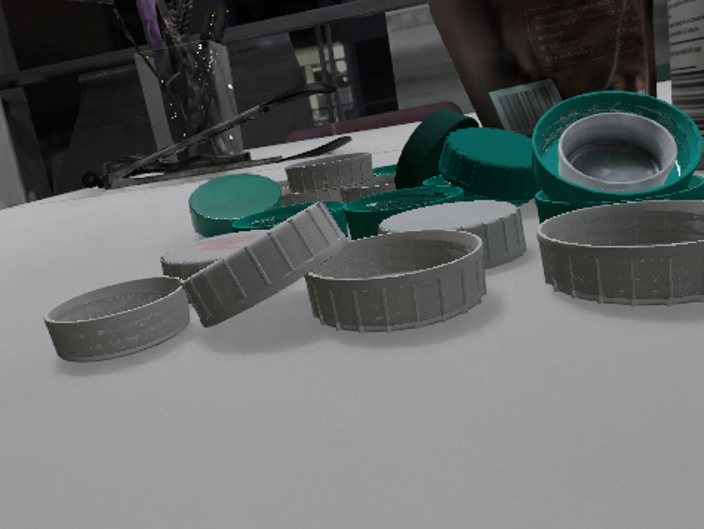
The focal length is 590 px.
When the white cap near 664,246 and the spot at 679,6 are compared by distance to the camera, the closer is the white cap near 664,246.
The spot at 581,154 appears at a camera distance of 6.6 inches.
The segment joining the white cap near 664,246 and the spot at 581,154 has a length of 2.7 inches.
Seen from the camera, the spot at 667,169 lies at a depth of 5.8 inches.
